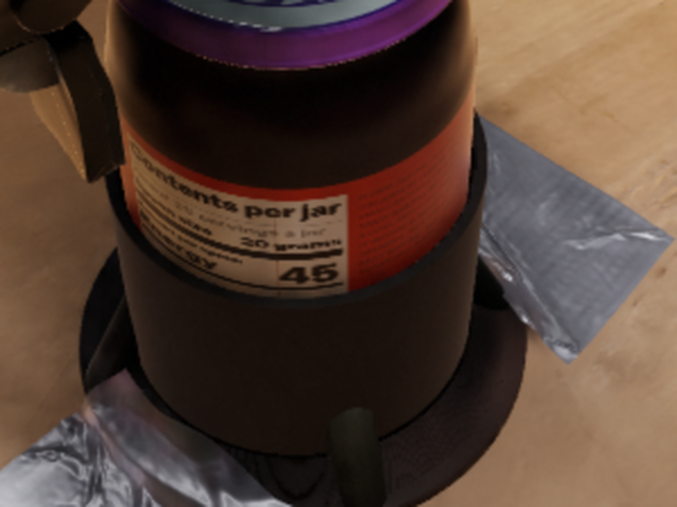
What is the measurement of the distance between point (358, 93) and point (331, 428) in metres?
0.096

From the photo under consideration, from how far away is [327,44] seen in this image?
27.1 cm

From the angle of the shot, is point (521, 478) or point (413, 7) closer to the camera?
point (413, 7)

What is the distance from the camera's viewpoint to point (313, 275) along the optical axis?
0.316 metres

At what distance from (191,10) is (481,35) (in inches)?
7.74

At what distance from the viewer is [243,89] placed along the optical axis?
284mm

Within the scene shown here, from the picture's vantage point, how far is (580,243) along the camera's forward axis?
412 mm

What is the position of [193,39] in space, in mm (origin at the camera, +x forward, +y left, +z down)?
(274, 24, -35)

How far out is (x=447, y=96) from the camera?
0.987 ft

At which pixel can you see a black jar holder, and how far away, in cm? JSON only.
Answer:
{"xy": [338, 397], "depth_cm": 34.8}

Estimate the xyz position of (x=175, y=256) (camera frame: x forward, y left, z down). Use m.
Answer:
(0.325, 0.032, 0.001)

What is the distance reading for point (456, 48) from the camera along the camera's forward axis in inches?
11.75

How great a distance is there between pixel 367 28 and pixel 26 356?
0.158 m

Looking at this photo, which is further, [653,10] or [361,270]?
[653,10]

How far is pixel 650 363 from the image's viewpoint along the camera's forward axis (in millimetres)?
390

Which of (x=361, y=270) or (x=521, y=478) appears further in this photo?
(x=521, y=478)

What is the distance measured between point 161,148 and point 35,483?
0.108m

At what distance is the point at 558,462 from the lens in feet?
1.228
